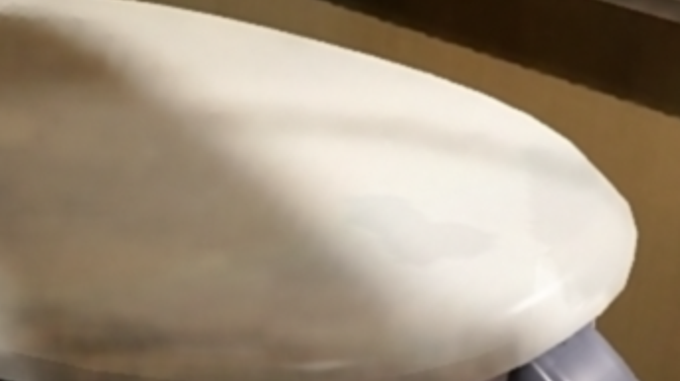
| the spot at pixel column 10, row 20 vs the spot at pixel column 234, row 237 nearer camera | the spot at pixel column 234, row 237 |
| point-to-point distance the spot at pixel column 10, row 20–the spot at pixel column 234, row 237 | 12.3cm |
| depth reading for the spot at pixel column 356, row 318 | 21.0cm |
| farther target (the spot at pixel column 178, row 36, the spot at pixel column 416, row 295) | the spot at pixel column 178, row 36 |
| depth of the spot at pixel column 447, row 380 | 21.2cm |
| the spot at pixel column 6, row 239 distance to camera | 22.5cm |
